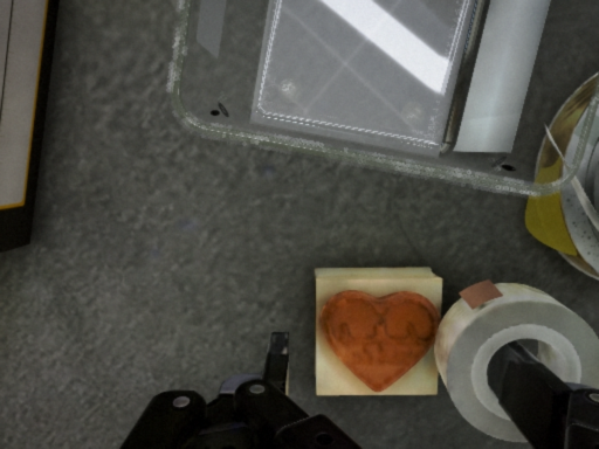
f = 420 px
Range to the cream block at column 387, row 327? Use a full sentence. The picture puts the cream block at column 387, row 327 at a depth of 167 mm.
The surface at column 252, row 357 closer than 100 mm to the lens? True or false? false
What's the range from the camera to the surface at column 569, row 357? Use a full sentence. The camera is separated from the surface at column 569, row 357 by 142 mm.
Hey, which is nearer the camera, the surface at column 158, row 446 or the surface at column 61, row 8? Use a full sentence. In the comparison between the surface at column 158, row 446 and the surface at column 61, row 8, the closer to the camera is the surface at column 158, row 446.
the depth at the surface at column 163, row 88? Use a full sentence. Seen from the camera, the surface at column 163, row 88 lies at a depth of 173 mm.
